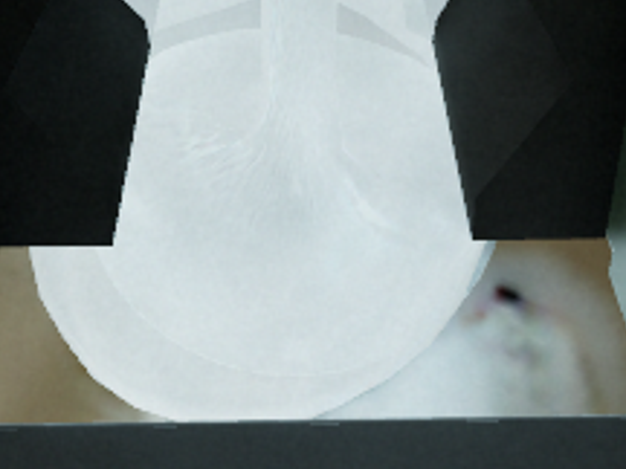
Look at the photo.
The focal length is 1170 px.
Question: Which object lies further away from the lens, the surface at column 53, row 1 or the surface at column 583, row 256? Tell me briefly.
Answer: The surface at column 583, row 256.

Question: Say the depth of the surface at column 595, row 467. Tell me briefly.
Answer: It's 1.0 inches away.

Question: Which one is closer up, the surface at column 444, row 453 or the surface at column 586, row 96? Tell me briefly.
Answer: The surface at column 444, row 453 is closer.

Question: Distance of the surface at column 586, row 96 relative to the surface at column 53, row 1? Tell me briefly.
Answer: Straight line: 1.2 inches.

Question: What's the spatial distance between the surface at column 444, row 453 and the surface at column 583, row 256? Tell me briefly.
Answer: approx 5.4 inches

